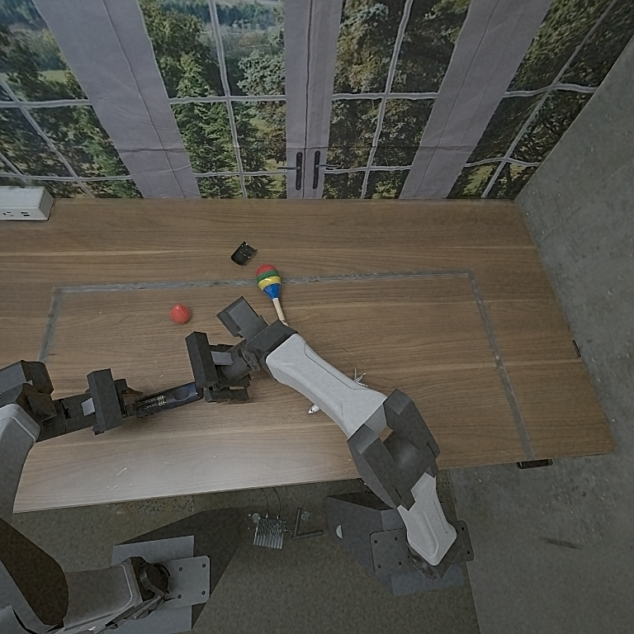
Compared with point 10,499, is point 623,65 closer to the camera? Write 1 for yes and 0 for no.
0
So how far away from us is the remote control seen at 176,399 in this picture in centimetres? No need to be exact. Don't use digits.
Seventy-five centimetres
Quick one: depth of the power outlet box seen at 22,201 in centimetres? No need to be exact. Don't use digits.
Eighty-seven centimetres
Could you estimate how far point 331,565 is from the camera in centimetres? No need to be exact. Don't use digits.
One hundred forty-one centimetres
